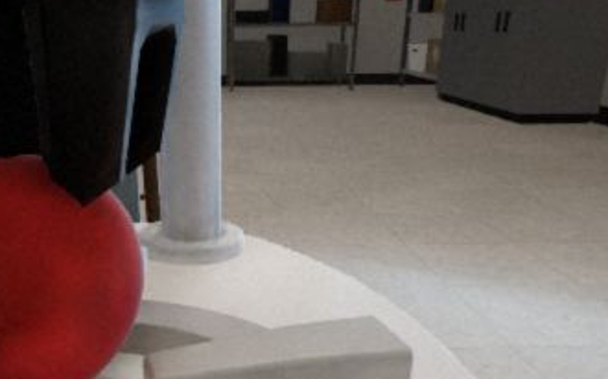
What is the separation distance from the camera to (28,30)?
3.95 inches

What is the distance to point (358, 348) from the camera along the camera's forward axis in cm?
12.9

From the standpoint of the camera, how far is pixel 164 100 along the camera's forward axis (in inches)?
5.03

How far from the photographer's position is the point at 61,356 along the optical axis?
0.100 metres

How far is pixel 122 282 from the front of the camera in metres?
0.111

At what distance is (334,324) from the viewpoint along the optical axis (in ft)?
0.456

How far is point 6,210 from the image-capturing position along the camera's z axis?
0.322ft

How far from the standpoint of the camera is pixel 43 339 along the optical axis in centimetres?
9.7

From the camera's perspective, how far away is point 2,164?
10.7 cm
